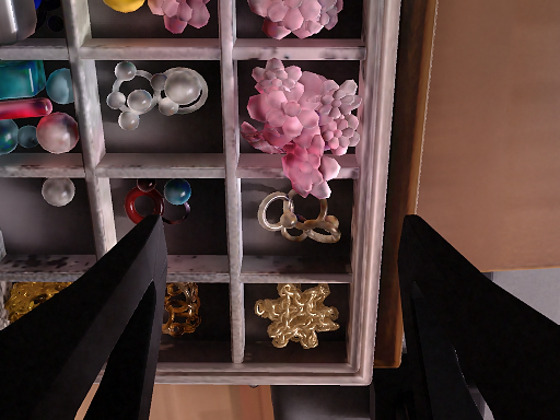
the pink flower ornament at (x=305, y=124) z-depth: 0.22 m
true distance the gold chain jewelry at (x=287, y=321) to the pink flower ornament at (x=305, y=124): 0.09 m
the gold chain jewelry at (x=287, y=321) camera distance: 0.28 m
